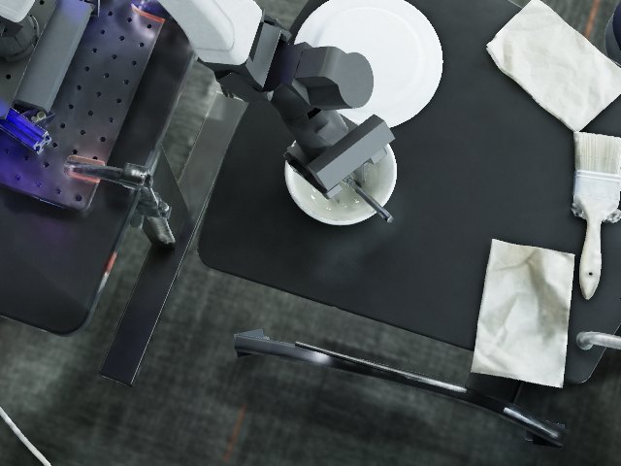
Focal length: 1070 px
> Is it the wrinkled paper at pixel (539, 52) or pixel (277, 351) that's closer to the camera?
the wrinkled paper at pixel (539, 52)
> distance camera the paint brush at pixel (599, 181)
1.31m
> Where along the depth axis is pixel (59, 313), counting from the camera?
1.21m
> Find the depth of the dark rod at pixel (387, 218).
1.22m
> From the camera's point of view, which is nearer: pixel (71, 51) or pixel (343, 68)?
pixel (343, 68)
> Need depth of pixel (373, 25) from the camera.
1.37m
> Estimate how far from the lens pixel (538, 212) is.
1.32m
